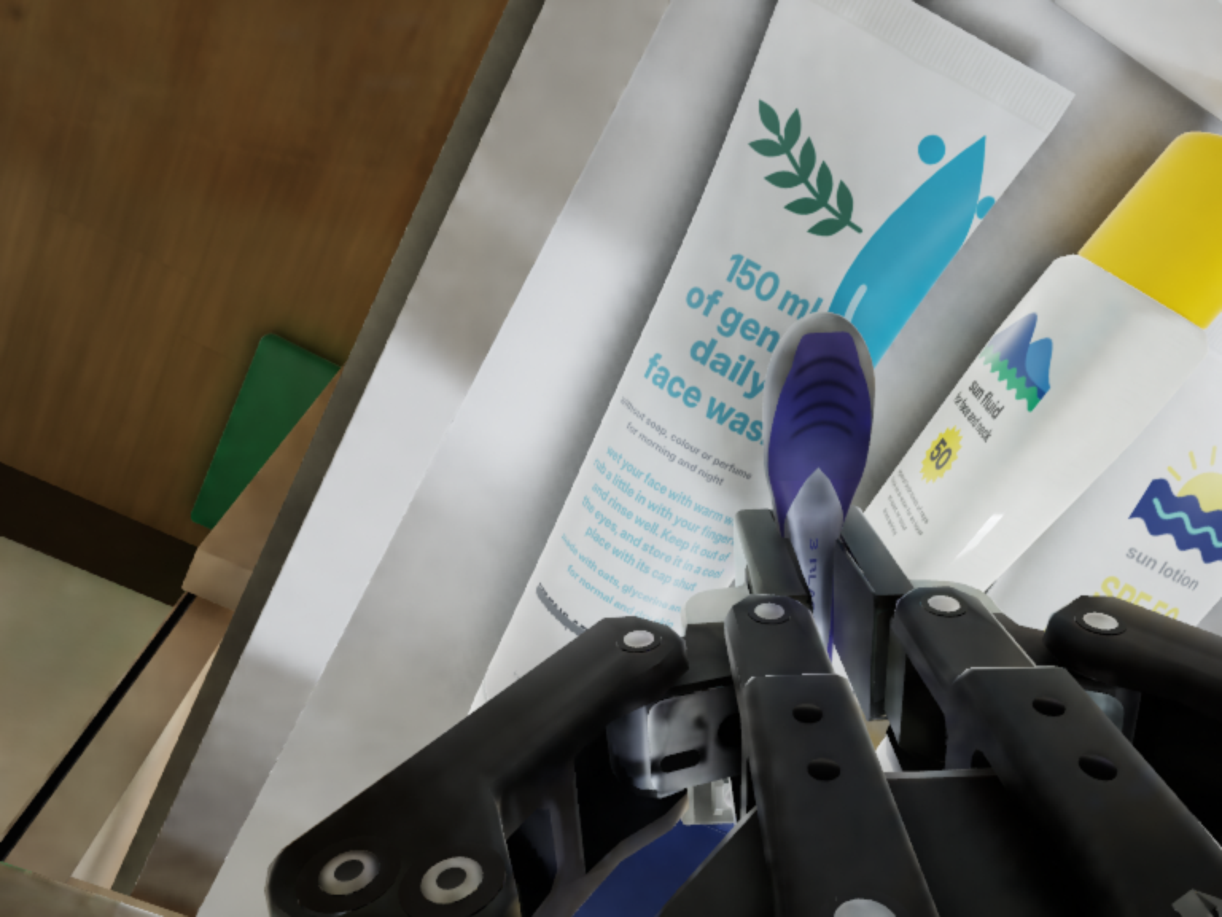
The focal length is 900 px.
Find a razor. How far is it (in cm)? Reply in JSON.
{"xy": [828, 417], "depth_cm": 14.1}
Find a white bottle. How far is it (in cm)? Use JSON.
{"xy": [1012, 408], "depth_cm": 17.7}
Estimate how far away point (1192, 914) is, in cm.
6.7
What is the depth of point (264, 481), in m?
0.322
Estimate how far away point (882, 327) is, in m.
0.179
